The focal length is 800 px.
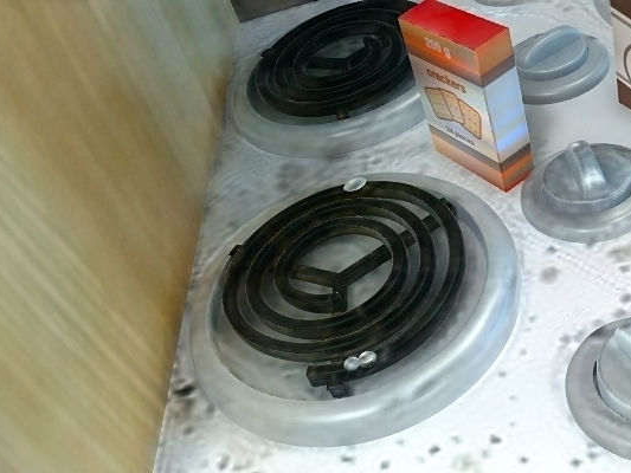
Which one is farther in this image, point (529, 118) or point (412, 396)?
point (529, 118)

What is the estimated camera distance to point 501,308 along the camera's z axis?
0.284 m

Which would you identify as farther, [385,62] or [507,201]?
[385,62]

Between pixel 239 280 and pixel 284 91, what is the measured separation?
0.133 m

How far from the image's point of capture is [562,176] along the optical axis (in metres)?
0.320

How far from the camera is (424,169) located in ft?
1.210

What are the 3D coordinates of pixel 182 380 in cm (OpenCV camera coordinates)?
(-5.4, 5.8, 32.4)

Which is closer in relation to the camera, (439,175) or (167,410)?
(167,410)

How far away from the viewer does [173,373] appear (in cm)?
32.9

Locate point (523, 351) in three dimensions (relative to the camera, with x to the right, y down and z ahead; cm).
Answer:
(7.3, 4.1, 28.1)

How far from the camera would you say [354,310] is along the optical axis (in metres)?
0.295

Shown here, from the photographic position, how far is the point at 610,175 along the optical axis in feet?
1.022

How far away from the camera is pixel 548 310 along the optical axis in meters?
0.290

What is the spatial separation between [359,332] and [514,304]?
5.7cm

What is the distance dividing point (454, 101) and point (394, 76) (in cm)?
7.4

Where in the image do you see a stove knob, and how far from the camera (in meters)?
[605, 177], 0.312 meters

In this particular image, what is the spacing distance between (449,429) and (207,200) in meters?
0.190

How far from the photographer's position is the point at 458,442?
10.40 inches
